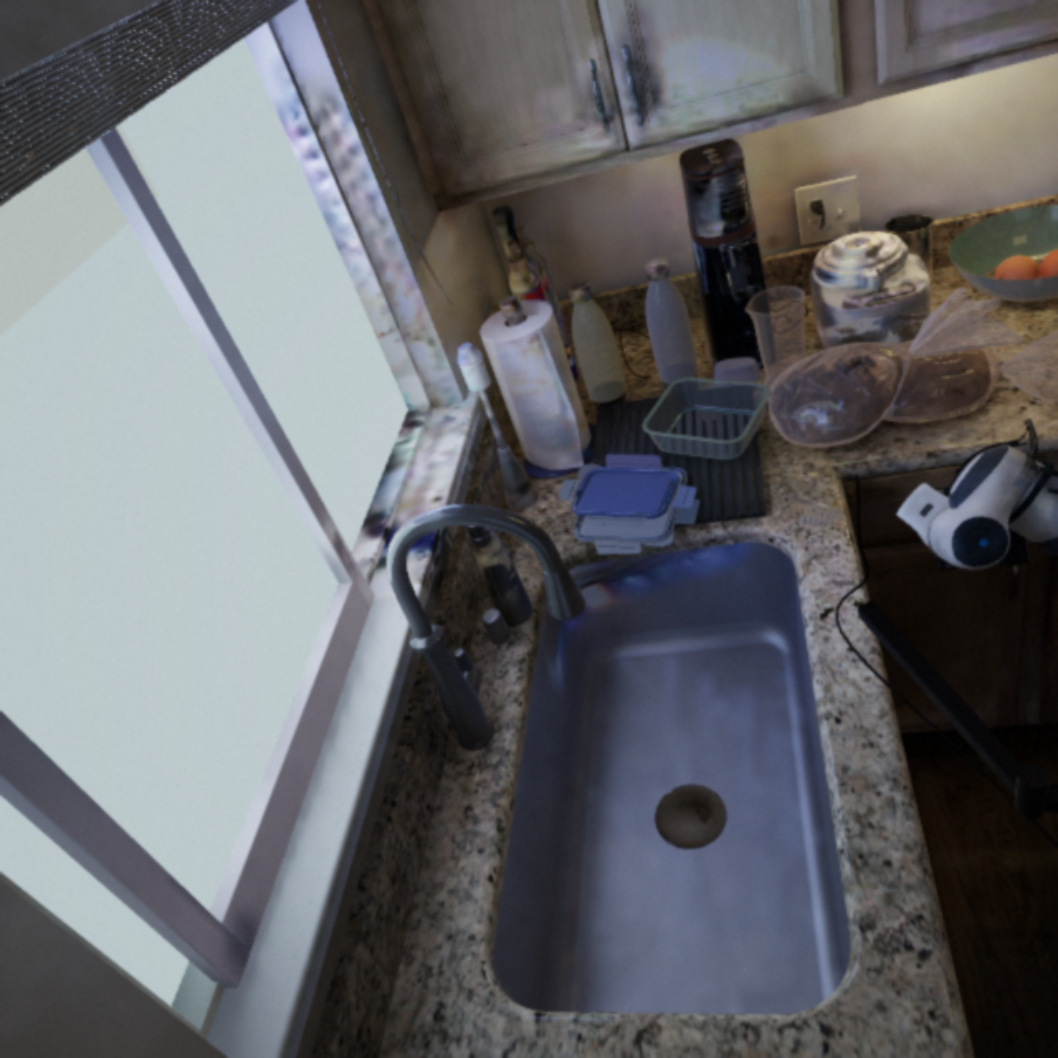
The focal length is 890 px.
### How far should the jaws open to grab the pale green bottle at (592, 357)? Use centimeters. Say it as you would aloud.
eight centimetres

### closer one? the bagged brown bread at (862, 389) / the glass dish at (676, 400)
the bagged brown bread

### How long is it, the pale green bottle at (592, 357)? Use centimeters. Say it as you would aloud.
twenty-six centimetres

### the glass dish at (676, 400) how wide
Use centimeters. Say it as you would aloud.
twenty centimetres

